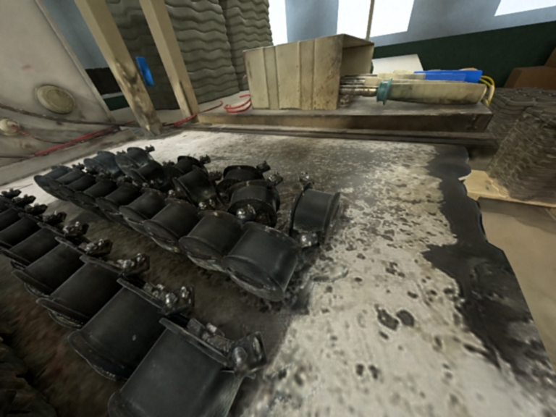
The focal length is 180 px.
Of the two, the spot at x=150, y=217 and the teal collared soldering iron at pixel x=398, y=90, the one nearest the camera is the spot at x=150, y=217.
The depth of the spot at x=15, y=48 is 25.8 centimetres.
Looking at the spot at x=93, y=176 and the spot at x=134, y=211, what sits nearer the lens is the spot at x=134, y=211.
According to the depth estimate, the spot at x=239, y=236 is 9.5 centimetres from the camera.
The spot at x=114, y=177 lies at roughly 21.3 centimetres from the camera.
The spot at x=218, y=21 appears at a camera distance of 72.9 centimetres.
